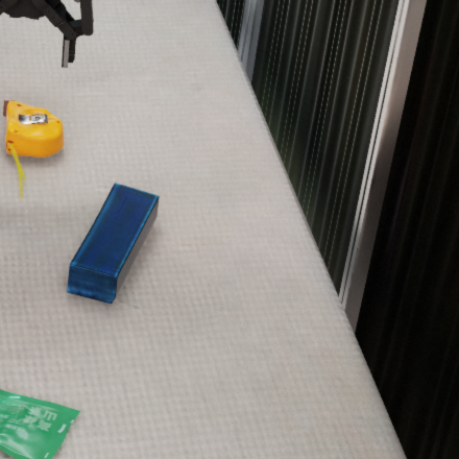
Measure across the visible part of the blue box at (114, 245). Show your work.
True size ≈ 5.8 cm
Edge pixels: (88, 231), (136, 256)
Size in pixels = √((136 − 88)² + (256 − 231)²) = 54 px
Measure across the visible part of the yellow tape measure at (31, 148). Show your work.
True size ≈ 6.7 cm
Edge pixels: (6, 150), (63, 146)
Size in pixels = √((63 − 6)² + (150 − 146)²) = 57 px
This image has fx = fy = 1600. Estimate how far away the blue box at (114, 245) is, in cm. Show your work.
Depth = focal length × true size / size in pixels = 1600 × 5.8 / 54 = 171.9 cm
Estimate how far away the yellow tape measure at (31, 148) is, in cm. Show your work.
Depth = focal length × true size / size in pixels = 1600 × 6.7 / 57 = 188.1 cm
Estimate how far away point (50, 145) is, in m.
1.862
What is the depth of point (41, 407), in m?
1.562
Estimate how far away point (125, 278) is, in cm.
171.9
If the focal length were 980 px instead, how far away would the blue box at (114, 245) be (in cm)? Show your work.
Depth = focal length × true size / size in pixels = 980 × 5.8 / 54 = 105.3 cm
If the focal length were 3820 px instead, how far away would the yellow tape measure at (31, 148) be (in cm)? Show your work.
Depth = focal length × true size / size in pixels = 3820 × 6.7 / 57 = 449.0 cm
